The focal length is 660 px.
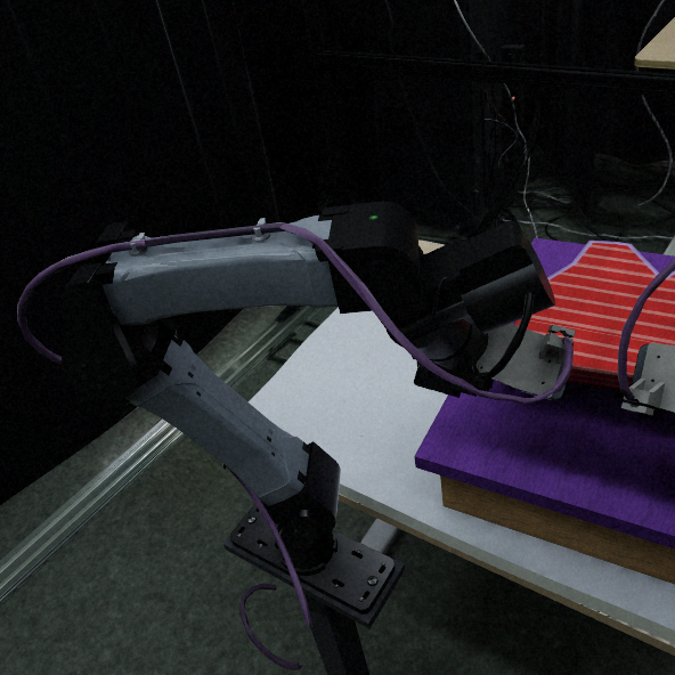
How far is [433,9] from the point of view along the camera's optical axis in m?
1.95

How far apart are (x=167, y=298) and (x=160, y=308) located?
0.040ft

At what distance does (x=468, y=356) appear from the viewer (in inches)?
21.82

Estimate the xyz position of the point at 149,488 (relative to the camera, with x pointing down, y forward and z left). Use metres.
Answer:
(0.400, 1.752, 0.497)

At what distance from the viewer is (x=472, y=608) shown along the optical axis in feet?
4.48

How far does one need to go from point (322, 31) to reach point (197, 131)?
0.46 meters

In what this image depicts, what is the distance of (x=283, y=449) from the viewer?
66.0 cm

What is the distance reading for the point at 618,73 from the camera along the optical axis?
4.866 ft

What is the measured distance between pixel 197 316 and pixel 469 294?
1707 millimetres

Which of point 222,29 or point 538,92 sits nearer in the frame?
point 222,29

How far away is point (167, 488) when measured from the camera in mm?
1742

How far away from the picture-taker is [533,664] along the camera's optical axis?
4.147ft

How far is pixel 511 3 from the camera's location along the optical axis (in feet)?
7.40

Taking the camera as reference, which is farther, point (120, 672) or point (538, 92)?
point (538, 92)

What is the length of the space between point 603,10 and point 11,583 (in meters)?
2.27

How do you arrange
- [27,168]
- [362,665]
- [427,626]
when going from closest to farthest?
[362,665] → [427,626] → [27,168]

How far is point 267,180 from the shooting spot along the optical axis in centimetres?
232.0

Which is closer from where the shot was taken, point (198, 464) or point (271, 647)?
point (271, 647)

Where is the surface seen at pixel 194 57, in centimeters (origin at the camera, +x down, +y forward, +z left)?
(-79.8, 187.6, 40.8)

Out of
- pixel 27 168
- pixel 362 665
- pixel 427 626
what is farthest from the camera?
pixel 27 168

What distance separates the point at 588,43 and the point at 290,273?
206.0cm

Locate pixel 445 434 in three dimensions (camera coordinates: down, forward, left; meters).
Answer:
(0.112, 0.756, -0.123)

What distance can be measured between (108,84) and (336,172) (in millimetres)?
755
